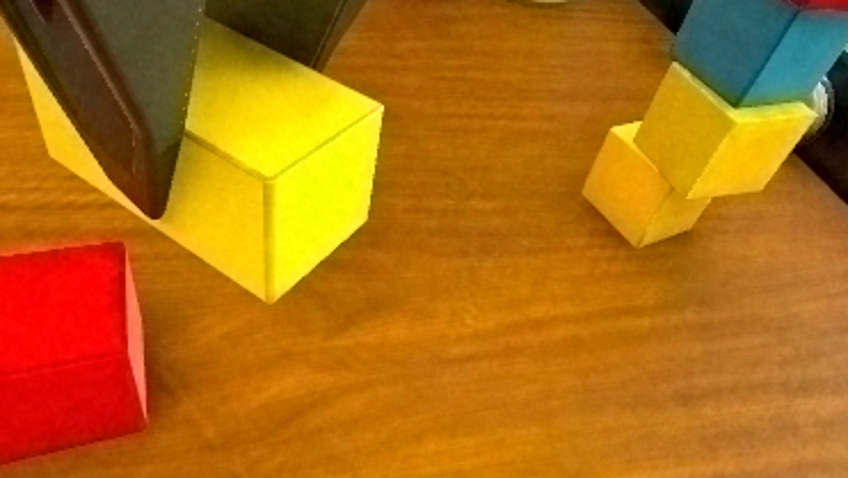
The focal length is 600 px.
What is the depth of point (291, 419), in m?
0.136
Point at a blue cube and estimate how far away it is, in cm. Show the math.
Pixel: (764, 35)
Edge pixels: (692, 5), (824, 73)
Span in the image = √((824 − 692)² + (73 − 5)²) = 148 px
Physical span ≈ 3.9 cm
Depth = focal length × physical span ÷ span in the image = 600 × 3.9 ÷ 148 = 15.8 cm
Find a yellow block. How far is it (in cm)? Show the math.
Pixel: (750, 152)
Edge pixels: (651, 105), (776, 167)
Span in the image = √((776 − 651)² + (167 − 105)²) = 140 px
Physical span ≈ 4.0 cm
Depth = focal length × physical span ÷ span in the image = 600 × 4.0 ÷ 140 = 17.1 cm
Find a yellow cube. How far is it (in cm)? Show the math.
Pixel: (627, 174)
Edge pixels: (601, 146), (679, 233)
Span in the image = √((679 − 601)² + (233 − 146)²) = 117 px
Physical span ≈ 4.1 cm
Depth = focal length × physical span ÷ span in the image = 600 × 4.1 ÷ 117 = 21.0 cm
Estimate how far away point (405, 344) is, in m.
0.156
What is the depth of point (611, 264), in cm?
19.2
